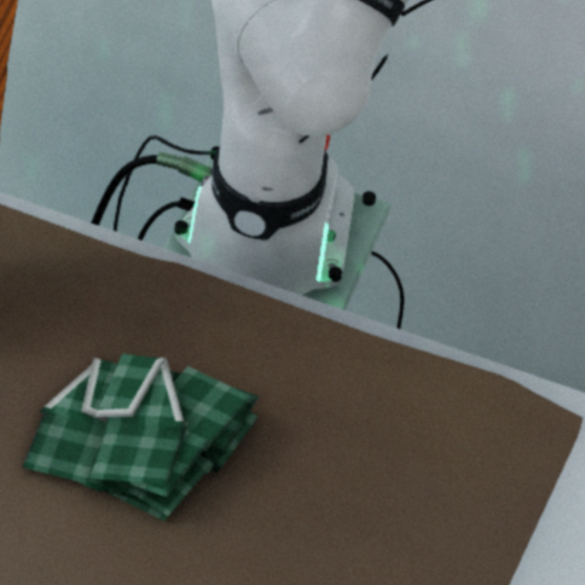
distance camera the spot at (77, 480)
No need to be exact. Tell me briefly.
Maybe 4.5 m.
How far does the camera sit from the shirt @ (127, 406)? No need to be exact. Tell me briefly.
Approximately 4.5 m.
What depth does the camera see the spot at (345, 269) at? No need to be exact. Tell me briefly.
About 4.9 m.
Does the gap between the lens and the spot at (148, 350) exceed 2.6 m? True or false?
True
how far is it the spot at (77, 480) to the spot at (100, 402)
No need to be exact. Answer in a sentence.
My estimate is 0.1 m.
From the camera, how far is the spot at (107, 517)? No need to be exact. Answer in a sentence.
It's roughly 4.4 m from the lens.
